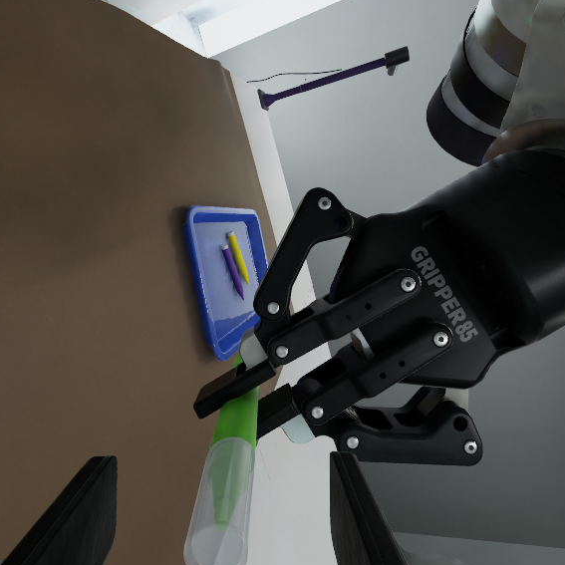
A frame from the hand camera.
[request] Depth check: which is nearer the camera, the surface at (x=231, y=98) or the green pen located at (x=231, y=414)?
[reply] The green pen located at (x=231, y=414) is in front.
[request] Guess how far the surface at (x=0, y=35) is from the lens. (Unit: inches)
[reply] It's 11.4 inches away.
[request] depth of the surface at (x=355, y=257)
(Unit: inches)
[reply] The camera is 5.7 inches from the surface at (x=355, y=257).
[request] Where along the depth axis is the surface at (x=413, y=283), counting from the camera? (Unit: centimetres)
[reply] 13.9 centimetres or so.
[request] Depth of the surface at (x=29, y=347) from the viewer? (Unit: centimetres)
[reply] It's about 29.8 centimetres away.
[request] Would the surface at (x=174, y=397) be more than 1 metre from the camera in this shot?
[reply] no
